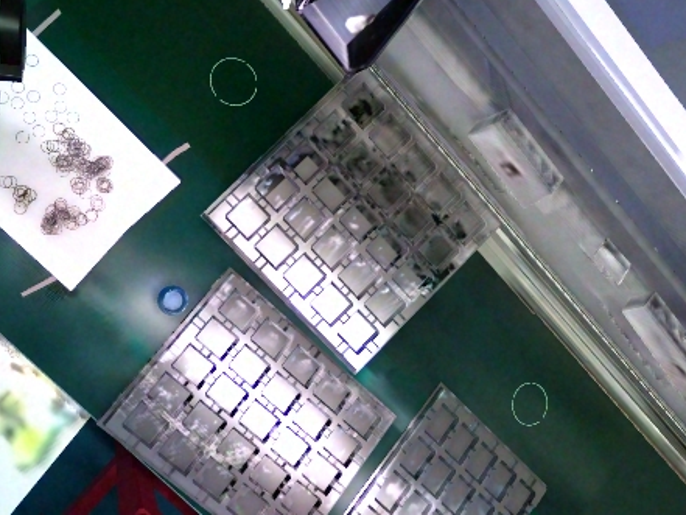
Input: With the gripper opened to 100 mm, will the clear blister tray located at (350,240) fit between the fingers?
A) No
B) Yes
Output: A) No
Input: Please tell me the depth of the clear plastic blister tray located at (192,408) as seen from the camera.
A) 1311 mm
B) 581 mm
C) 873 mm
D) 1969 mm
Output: C) 873 mm
